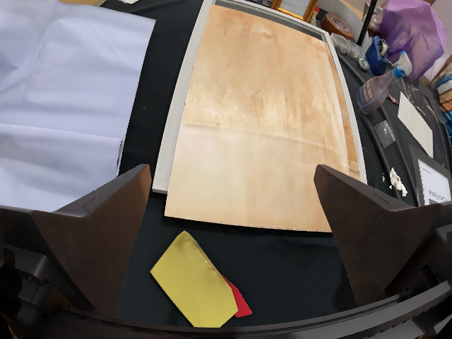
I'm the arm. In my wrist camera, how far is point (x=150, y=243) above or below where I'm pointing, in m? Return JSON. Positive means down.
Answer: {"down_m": 0.19}
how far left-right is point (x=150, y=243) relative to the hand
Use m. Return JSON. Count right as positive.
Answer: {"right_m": -0.11}
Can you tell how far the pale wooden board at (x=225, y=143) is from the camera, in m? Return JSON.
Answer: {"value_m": 0.37}
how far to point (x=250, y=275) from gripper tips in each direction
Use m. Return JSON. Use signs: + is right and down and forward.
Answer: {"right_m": 0.04, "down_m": 0.25, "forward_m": 0.10}
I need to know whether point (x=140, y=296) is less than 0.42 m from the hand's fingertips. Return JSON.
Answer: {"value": true}
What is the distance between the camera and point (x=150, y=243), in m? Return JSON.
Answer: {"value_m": 0.31}
